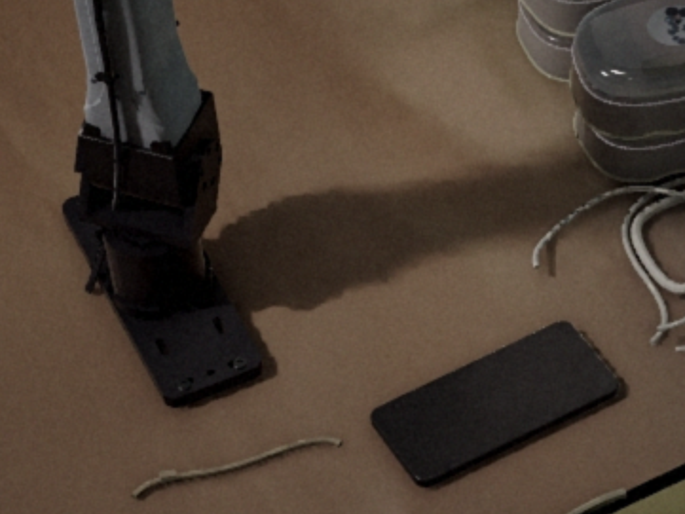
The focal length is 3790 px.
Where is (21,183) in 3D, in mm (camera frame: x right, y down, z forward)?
(-220, -51, 2602)

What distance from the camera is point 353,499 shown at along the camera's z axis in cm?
238.7

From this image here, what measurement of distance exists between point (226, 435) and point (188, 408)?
0.115ft

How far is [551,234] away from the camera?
2.518m

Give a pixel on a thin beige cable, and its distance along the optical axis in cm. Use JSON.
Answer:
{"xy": [137, 494], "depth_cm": 240.0}

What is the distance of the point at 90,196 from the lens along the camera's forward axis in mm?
2456

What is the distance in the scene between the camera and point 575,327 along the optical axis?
2.468 metres

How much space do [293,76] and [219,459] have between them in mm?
345

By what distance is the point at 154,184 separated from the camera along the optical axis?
7.939ft

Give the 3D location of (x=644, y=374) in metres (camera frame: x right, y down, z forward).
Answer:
(0.194, 0.076, 2.435)

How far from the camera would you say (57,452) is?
7.992 feet

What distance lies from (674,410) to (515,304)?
140 mm

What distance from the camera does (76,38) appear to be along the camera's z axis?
2.693m

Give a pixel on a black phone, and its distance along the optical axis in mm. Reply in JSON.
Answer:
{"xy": [522, 374], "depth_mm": 2433}

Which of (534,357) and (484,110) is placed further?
(484,110)

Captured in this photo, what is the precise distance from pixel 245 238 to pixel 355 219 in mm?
75

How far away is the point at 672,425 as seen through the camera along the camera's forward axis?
7.889 ft

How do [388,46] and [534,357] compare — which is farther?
[388,46]
